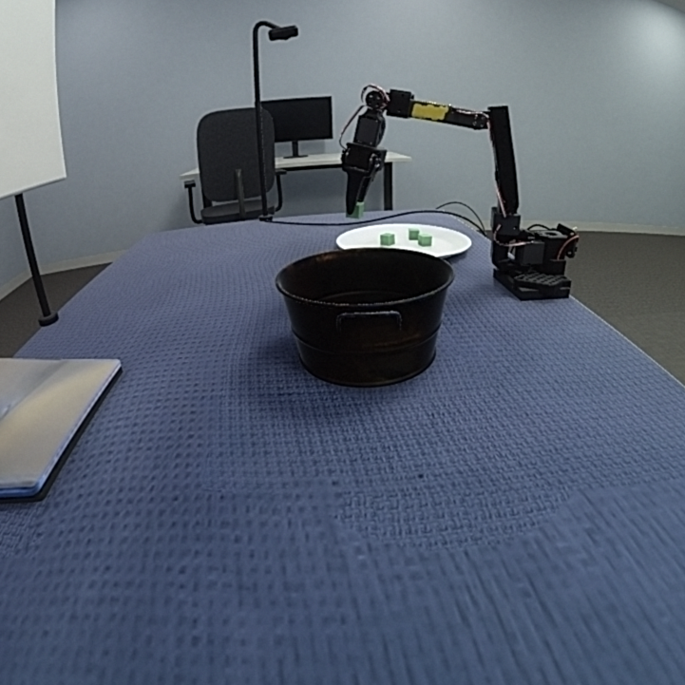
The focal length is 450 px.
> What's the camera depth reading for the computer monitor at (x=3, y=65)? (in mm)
298mm.
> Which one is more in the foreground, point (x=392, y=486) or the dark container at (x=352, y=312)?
Point (x=392, y=486).
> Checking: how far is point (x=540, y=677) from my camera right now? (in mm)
160mm.
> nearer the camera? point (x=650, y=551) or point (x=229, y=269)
Point (x=650, y=551).
